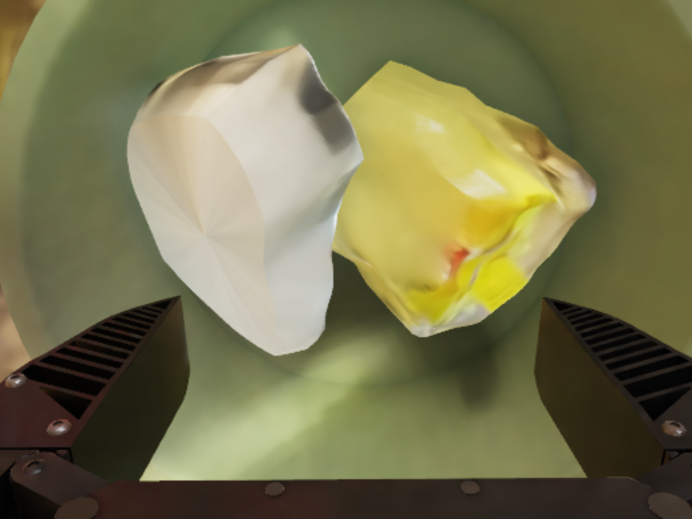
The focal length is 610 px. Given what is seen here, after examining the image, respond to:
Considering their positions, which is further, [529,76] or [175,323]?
[529,76]

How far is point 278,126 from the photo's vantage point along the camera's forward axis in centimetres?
22.2

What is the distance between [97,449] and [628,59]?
0.227 meters

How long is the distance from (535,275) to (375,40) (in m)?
0.148

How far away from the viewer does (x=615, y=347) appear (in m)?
0.136

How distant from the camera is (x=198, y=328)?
1.073 ft

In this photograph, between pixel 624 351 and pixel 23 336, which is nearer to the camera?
pixel 624 351

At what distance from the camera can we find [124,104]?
25.9cm

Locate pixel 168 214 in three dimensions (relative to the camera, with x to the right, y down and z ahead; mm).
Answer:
(-79, -20, 274)

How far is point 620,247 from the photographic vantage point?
286 mm

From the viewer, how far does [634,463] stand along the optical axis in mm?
115

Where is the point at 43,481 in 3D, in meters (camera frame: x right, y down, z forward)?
(-0.047, 0.035, 0.097)

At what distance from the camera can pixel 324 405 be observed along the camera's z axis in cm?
34.0

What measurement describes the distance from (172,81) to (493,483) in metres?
0.220

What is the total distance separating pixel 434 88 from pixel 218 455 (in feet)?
0.651

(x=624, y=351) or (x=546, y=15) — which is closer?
(x=624, y=351)

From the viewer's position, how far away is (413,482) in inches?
3.07
